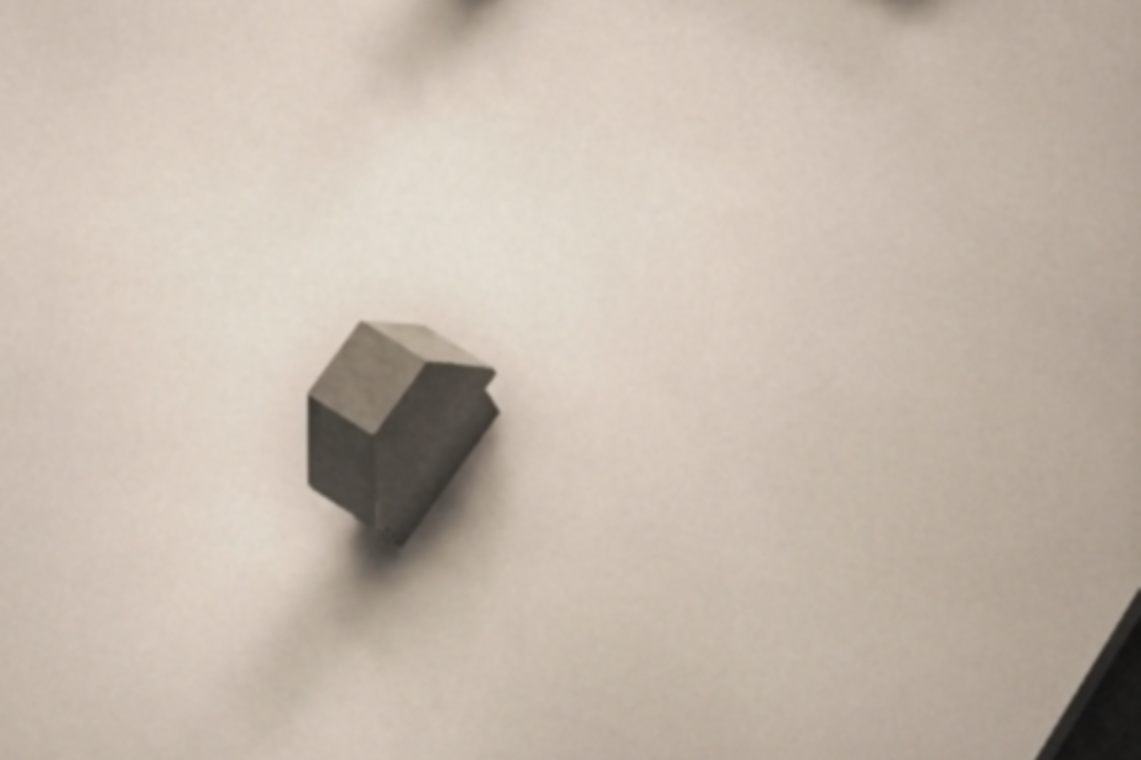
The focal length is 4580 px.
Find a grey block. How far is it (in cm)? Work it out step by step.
Location: (397, 435)
Endpoints: (332, 502), (448, 340)
Span in pixels = √((448 - 332)² + (502 - 340)²) = 199 px
Actual span ≈ 2.1 cm
Depth = focal length · actual span / span in pixels = 4580 · 2.1 / 199 = 48.3 cm
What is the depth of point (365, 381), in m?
0.47
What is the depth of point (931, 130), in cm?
49.0
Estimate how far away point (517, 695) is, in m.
0.48
